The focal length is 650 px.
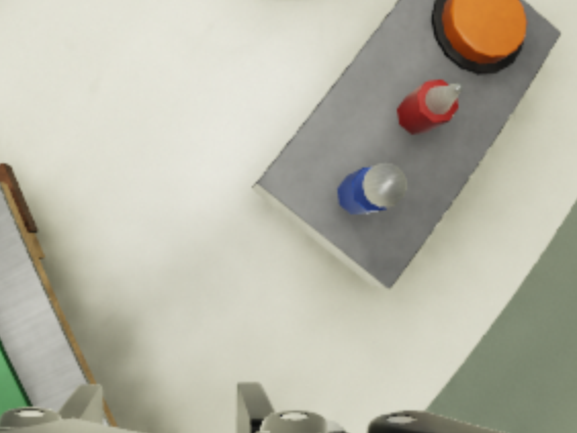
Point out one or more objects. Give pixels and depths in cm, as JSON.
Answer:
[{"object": "control box", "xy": [361, 125], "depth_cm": 26.4}]

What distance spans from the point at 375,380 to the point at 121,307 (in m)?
0.12

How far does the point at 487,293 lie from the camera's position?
0.983 feet

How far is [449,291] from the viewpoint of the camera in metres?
0.30

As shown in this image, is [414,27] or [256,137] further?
[256,137]

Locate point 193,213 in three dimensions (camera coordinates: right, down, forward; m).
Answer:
(-0.042, -0.001, 0.284)

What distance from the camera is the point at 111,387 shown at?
277 mm

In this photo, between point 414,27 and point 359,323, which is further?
point 359,323

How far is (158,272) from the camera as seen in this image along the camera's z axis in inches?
11.07

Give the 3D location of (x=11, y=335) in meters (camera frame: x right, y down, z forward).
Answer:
(-0.095, 0.044, 0.211)

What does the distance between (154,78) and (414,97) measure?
11.8cm

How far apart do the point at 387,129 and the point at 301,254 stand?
67mm

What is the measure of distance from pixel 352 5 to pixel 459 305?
0.15 m

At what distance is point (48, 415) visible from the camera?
0.352 ft

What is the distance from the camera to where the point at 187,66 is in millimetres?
286

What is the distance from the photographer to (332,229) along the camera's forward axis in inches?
10.26

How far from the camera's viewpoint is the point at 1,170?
262 mm
